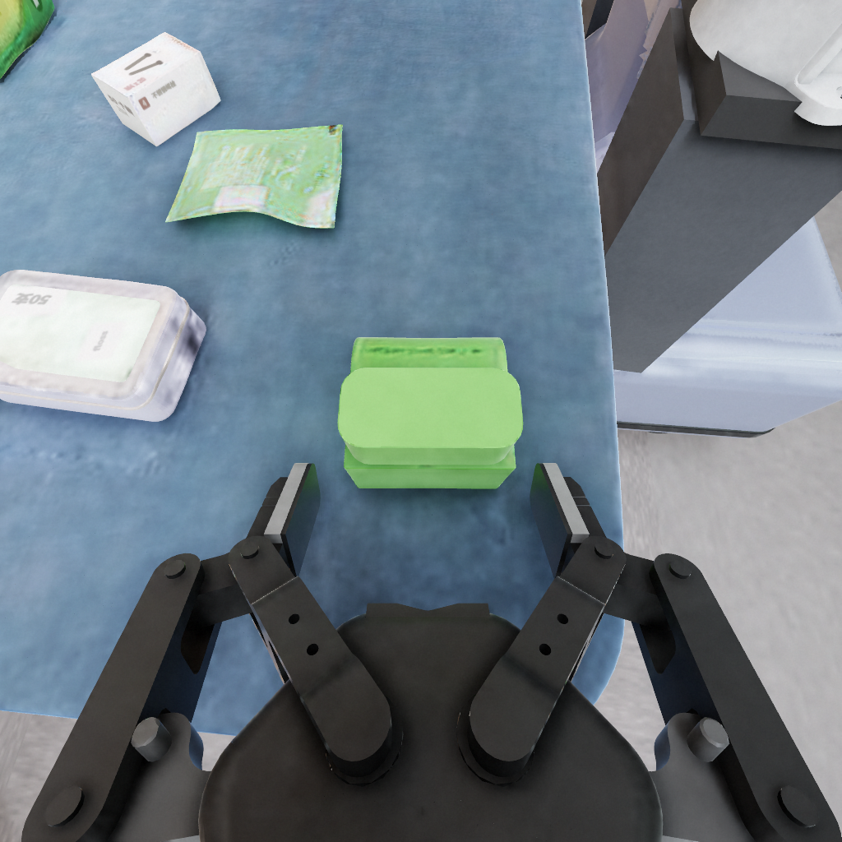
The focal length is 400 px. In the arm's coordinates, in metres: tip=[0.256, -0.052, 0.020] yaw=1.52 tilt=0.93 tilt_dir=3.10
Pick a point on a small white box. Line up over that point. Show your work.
Small white box: at (151, 76)
Spot straight below the gripper: (424, 482)
Error right in the picture ≈ -0.168 m
Error up in the picture ≈ 0.245 m
Picture right, in the arm's axes = (cos(yaw), sin(yaw)) = (cos(1.52), sin(1.52)) = (0.051, 0.999)
Picture up, in the arm's axes = (-sin(yaw), cos(yaw)) = (-0.999, 0.051)
Move = error right × picture right + error up × picture up = -0.168 × (0.051, 0.999) + 0.245 × (-0.999, 0.051) = (-0.253, -0.155) m
Goal = tip + move = (0.256, -0.052) + (-0.253, -0.155) = (0.003, -0.207) m
Length of the move = √((-0.253)² + (-0.155)²) = 0.297 m
Lined up to begin with (within 0.02 m)? 0.297 ≥ 0.02, so no
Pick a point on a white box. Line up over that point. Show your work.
White box: at (115, 329)
Spot straight below the gripper: (424, 482)
Error right in the picture ≈ -0.138 m
Error up in the picture ≈ 0.063 m
Picture right, in the arm's axes = (cos(yaw), sin(yaw)) = (cos(1.52), sin(1.52)) = (0.051, 0.999)
Picture up, in the arm's axes = (-sin(yaw), cos(yaw)) = (-0.999, 0.051)
Move = error right × picture right + error up × picture up = -0.138 × (0.051, 0.999) + 0.063 × (-0.999, 0.051) = (-0.070, -0.135) m
Goal = tip + move = (0.256, -0.052) + (-0.070, -0.135) = (0.186, -0.187) m
Length of the move = √((-0.070)² + (-0.135)²) = 0.152 m
Lined up to begin with (within 0.02 m)? 0.152 ≥ 0.02, so no
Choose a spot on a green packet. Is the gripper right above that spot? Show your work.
Green packet: at (303, 170)
Spot straight below the gripper: (424, 482)
Error right in the picture ≈ -0.076 m
Error up in the picture ≈ 0.196 m
Picture right, in the arm's axes = (cos(yaw), sin(yaw)) = (cos(1.52), sin(1.52)) = (0.051, 0.999)
Picture up, in the arm's axes = (-sin(yaw), cos(yaw)) = (-0.999, 0.051)
Move = error right × picture right + error up × picture up = -0.076 × (0.051, 0.999) + 0.196 × (-0.999, 0.051) = (-0.200, -0.066) m
Goal = tip + move = (0.256, -0.052) + (-0.200, -0.066) = (0.056, -0.118) m
Length of the move = √((-0.200)² + (-0.066)²) = 0.211 m
Lined up (within 0.02 m)? 0.211 ≥ 0.02, so no
